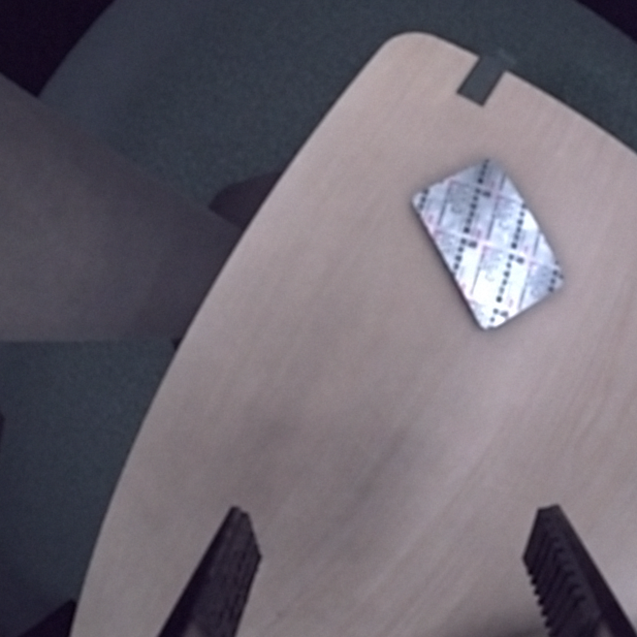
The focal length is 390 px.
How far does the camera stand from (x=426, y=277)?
8.15 inches

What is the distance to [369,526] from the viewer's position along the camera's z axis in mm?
212

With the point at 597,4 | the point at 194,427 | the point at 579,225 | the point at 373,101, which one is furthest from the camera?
the point at 597,4

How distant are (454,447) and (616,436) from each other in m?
0.106

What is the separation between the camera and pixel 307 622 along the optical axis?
221 millimetres

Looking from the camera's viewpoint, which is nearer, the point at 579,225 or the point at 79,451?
the point at 579,225

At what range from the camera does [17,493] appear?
44.78 inches

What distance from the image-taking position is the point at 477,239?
0.630ft

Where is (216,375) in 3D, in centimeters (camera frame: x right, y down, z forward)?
(-6.4, 3.6, 23.4)

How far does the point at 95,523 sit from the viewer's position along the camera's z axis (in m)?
1.033

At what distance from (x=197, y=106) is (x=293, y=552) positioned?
1.108 meters

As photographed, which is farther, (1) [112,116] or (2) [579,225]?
(1) [112,116]

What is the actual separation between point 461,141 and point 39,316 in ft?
0.982

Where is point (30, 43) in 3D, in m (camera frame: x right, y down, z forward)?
(-1.208, -0.987, 0.947)

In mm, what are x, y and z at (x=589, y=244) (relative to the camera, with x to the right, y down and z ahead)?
(160, -41, 185)

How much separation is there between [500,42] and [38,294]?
1.152 meters

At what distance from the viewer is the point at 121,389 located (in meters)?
0.994

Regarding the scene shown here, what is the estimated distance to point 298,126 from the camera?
893mm

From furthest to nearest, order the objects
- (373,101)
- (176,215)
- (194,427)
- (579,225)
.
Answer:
1. (176,215)
2. (194,427)
3. (373,101)
4. (579,225)

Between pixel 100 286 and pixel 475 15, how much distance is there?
3.812 feet

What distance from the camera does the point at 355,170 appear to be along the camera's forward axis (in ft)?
0.711

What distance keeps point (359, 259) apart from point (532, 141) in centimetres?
13.3

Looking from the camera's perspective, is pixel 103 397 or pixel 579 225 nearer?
pixel 579 225
